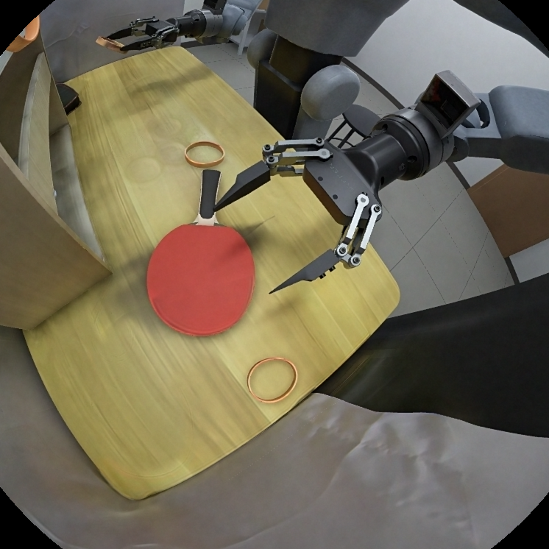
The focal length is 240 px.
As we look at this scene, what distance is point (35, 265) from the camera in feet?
0.518

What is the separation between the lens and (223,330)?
1.002 feet

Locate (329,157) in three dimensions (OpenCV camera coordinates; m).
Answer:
(0.047, -0.099, 0.185)

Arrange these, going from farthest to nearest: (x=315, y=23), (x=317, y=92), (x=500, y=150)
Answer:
(x=317, y=92)
(x=315, y=23)
(x=500, y=150)

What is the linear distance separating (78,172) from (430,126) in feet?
1.746

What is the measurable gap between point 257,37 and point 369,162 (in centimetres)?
50.3

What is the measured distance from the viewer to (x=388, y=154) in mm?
177

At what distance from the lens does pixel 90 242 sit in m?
0.282

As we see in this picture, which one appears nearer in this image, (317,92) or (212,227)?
(212,227)

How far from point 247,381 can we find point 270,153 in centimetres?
27.2

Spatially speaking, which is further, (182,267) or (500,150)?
(182,267)

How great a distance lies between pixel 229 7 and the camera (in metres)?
0.295

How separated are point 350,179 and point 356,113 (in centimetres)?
122.1

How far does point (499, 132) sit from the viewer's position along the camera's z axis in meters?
0.145

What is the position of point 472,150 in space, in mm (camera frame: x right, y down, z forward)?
(229, -142, 185)

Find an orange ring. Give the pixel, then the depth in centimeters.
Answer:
(257, 363), 30.6 centimeters

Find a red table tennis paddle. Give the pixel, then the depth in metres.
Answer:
[212,291], 0.315 metres

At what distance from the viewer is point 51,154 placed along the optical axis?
0.949 ft

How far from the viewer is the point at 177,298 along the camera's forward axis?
11.79 inches
